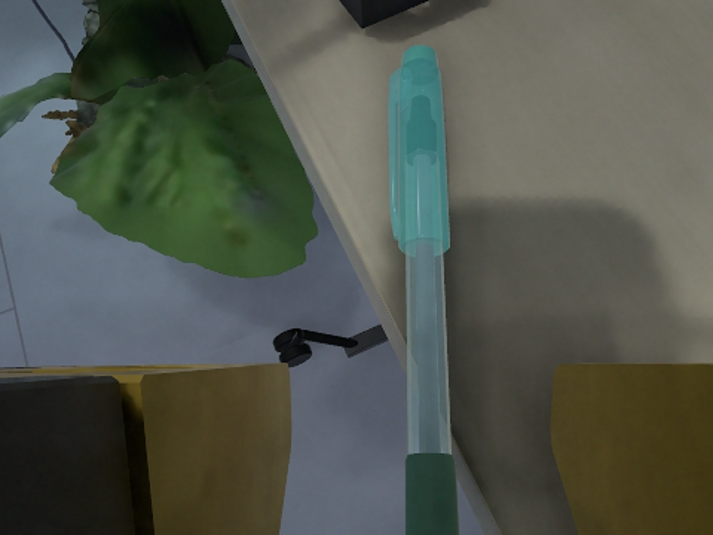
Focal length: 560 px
### To point my fingers straight at the green pen, up or down in my image?
(A) down
(B) up
B

### if the hand moves 150 millimetres straight ahead, does it still fall short of point <324, 94>
(A) Yes
(B) No
B

### Sideways and up-down adjustment to point the claw at point <608, 260>?
(A) 43 millimetres to the right, then 15 millimetres up
(B) 43 millimetres to the left, then 15 millimetres up
A

### how much up/down does the arm need to go, in the tool frame, to face point <324, 94> straight on
(A) 52 millimetres up
(B) 52 millimetres down
A

### gripper has to go right for point <324, 94>?
(A) No
(B) Yes
A

